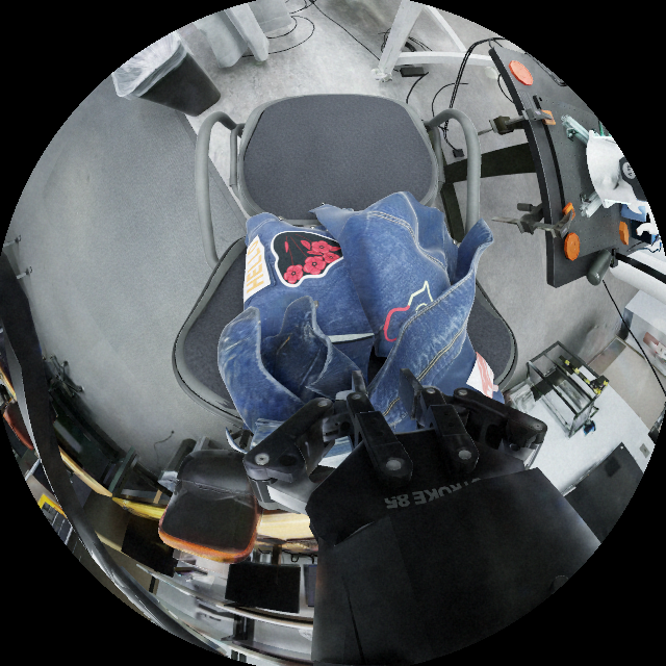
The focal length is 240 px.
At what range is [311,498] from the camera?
62 mm

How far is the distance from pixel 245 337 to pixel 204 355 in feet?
0.429

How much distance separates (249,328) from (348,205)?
515 mm

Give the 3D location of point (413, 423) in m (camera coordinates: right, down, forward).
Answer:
(0.075, 0.084, 0.199)

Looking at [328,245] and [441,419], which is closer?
[441,419]

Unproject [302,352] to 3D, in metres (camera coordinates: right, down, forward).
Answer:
(-0.027, 0.017, 0.203)

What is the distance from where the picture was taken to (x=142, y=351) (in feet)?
4.197

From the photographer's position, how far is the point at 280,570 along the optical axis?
3.055 ft

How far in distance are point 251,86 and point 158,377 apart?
1902mm

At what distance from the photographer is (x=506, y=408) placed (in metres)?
0.092

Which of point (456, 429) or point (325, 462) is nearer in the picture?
point (456, 429)

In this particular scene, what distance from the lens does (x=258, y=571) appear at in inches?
36.55

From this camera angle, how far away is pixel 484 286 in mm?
1127

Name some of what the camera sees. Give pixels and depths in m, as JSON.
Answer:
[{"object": "dark rounded cylinder", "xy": [593, 280], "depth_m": 0.317}, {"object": "waste bin", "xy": [213, 95], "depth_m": 0.574}, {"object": "office chair", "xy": [208, 495], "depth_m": 0.782}]

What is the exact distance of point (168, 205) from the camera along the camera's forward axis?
2.882 ft

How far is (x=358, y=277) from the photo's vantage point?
0.255m

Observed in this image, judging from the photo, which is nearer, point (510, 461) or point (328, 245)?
point (510, 461)

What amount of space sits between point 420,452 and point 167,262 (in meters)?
1.398
